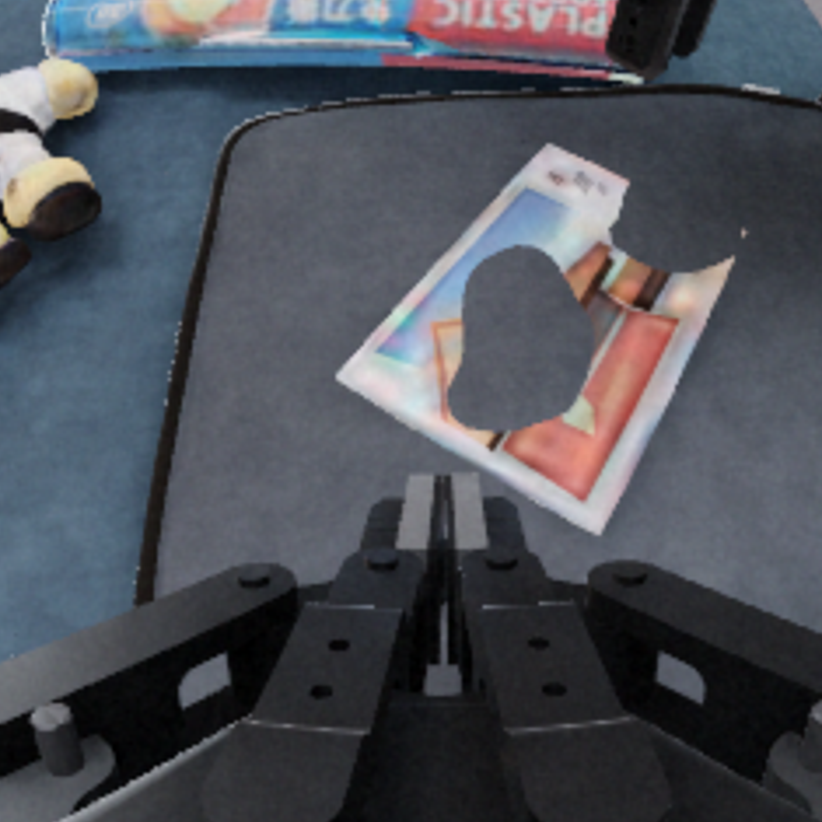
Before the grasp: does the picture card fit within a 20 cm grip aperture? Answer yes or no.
yes
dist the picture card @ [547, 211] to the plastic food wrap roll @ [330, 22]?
13.4 cm
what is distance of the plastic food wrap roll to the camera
33.0 cm
